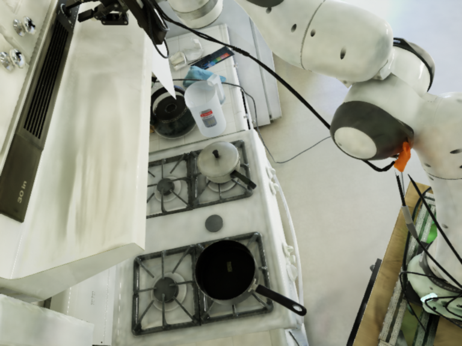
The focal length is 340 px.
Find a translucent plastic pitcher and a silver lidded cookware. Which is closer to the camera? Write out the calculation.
Translucent plastic pitcher: pixel (207, 101), depth ≈ 141.6 cm
Silver lidded cookware: pixel (219, 157), depth ≈ 124.5 cm
Compare the depths: 124.5 < 141.6
Closer to the camera: silver lidded cookware
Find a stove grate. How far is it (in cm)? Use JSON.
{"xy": [194, 176], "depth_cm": 133.7}
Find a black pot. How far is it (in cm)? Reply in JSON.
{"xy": [233, 283], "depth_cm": 106.8}
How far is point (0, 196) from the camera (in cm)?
47.4
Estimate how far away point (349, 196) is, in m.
2.153
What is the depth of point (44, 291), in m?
0.516
